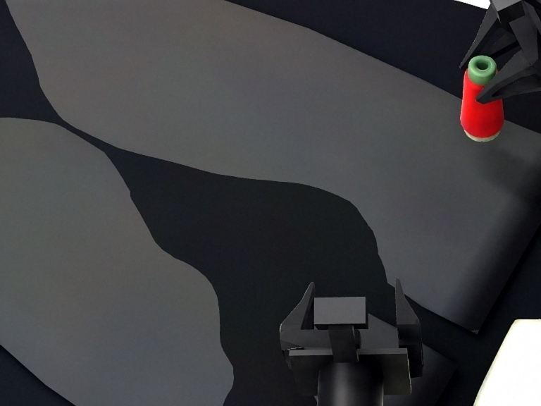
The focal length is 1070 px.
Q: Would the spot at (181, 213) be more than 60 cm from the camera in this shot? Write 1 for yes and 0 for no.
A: 1
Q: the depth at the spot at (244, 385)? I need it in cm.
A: 108.3
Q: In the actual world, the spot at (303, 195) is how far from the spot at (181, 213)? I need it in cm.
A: 13.6
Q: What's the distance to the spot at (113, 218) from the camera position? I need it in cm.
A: 118.0
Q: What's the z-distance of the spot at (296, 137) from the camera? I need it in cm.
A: 120.6
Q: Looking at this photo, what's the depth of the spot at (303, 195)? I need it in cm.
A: 117.4
